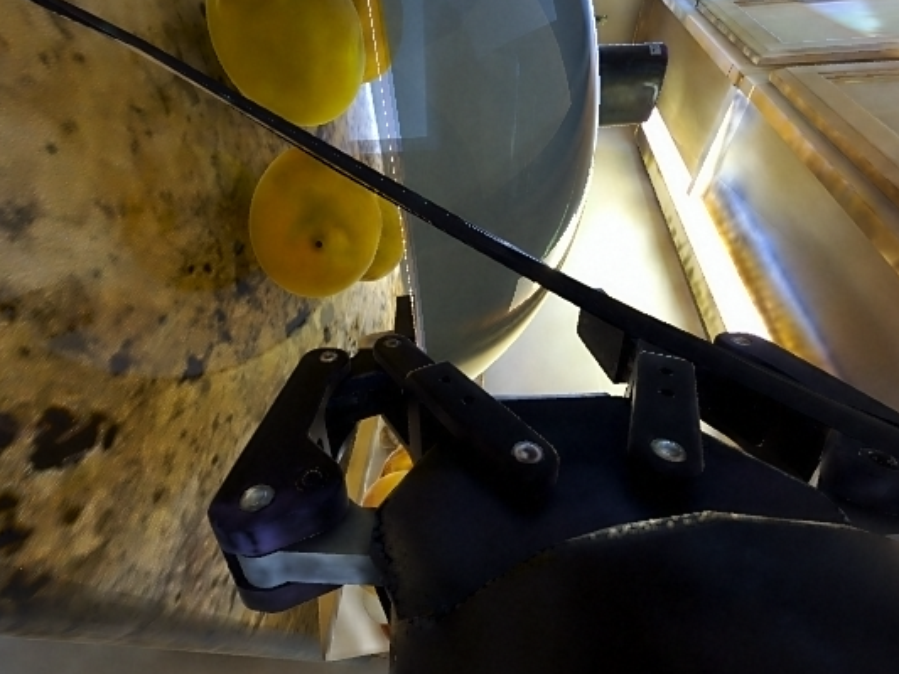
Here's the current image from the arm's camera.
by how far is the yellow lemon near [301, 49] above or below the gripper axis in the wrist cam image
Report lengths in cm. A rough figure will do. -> up: 9
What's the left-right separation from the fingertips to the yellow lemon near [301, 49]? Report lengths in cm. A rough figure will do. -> left: 7
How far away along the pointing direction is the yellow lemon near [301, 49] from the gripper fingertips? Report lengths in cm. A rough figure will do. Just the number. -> 2
